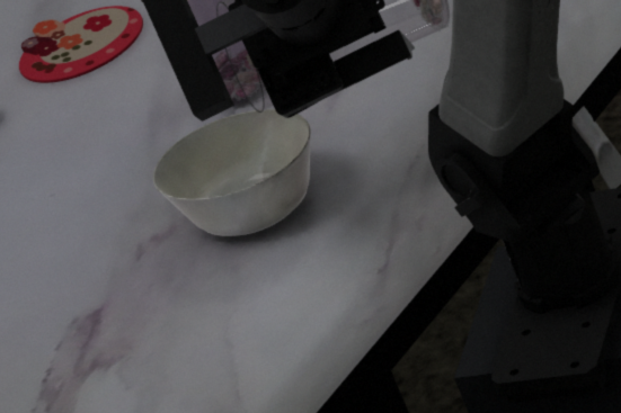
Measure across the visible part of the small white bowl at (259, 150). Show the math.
True size ~ 10.8 cm
Edge pixels: (166, 199), (309, 151)
Size in pixels = sqrt((309 - 166)**2 + (199 - 151)**2) = 151 px
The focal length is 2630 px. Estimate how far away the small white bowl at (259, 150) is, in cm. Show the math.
Depth = focal length * true size / size in pixels = 2630 * 10.8 / 151 = 188.1 cm
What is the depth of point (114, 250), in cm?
196.1
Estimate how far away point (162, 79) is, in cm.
216.6
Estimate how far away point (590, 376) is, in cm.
161.5
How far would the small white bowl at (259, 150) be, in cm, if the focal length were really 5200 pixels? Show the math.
Depth = focal length * true size / size in pixels = 5200 * 10.8 / 151 = 371.9 cm
